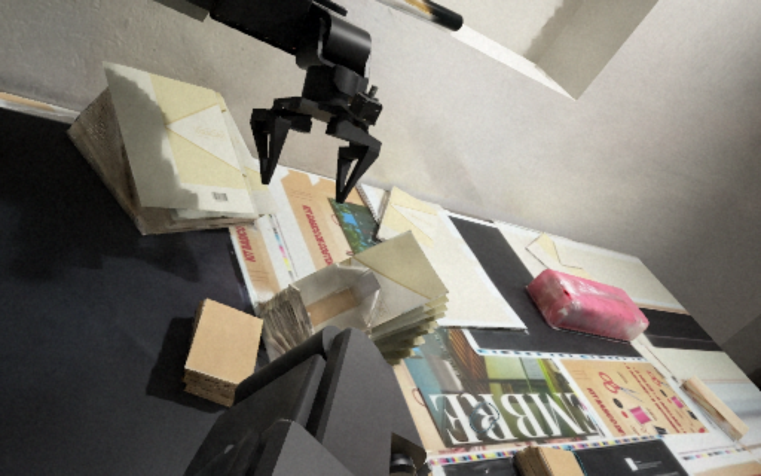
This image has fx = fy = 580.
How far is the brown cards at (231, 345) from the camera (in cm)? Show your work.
Real size ≈ 7.0 cm
Edges: (194, 333), (256, 353)
Apparent size = √((256 − 194)² + (353 − 333)²) = 65 px
Depth = focal length × real size / apparent size = 580 × 7.0 / 65 = 62.5 cm
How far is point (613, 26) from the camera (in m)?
1.230
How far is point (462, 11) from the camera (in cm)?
119.3
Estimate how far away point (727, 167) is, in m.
1.729
